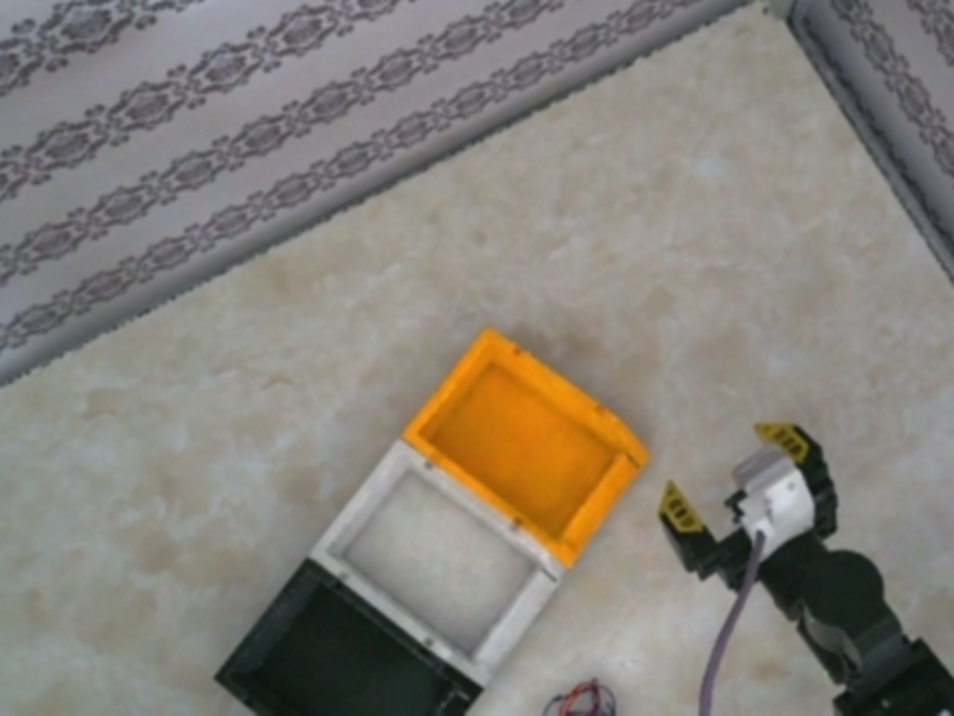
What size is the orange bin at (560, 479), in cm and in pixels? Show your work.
True size ≈ 18.2 cm
Opposite edges: (447, 377), (611, 505)
Size in the image = √((611 - 447)² + (505 - 377)²) = 208 px
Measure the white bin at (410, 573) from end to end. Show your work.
True size ≈ 18.6 cm
Opposite edges: (353, 497), (526, 627)
Size in the image = √((526 - 353)² + (627 - 497)²) = 216 px
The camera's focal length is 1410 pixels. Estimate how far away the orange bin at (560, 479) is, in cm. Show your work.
Distance = focal length · true size / size in the image = 1410 · 18.2 / 208 = 123.4 cm
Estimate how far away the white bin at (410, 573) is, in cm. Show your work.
Distance = focal length · true size / size in the image = 1410 · 18.6 / 216 = 121.4 cm
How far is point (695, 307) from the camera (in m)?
1.309
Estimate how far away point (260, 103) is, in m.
1.068
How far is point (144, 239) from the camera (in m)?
1.173
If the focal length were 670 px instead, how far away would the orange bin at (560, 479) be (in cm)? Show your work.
Distance = focal length · true size / size in the image = 670 · 18.2 / 208 = 58.6 cm
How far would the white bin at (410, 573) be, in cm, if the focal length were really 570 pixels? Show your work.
Distance = focal length · true size / size in the image = 570 · 18.6 / 216 = 49.1 cm
